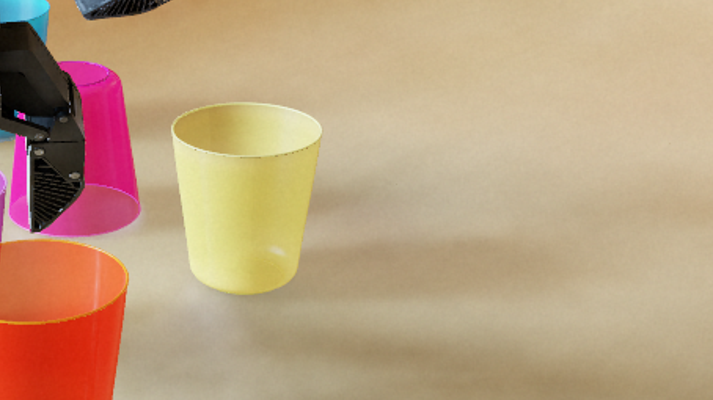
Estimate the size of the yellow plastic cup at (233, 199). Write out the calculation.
Physical size ≈ 10.5 cm
Edges: (217, 290), (252, 102)
Size in the image = √((252 - 217)² + (290 - 102)²) = 191 px
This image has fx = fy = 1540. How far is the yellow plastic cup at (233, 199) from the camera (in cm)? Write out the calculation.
Distance = focal length × physical size / size in the image = 1540 × 10.5 / 191 = 84.7 cm
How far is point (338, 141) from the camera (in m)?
1.009
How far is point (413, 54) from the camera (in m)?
1.177
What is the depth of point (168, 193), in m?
0.932
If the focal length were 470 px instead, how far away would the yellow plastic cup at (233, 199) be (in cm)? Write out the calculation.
Distance = focal length × physical size / size in the image = 470 × 10.5 / 191 = 25.8 cm
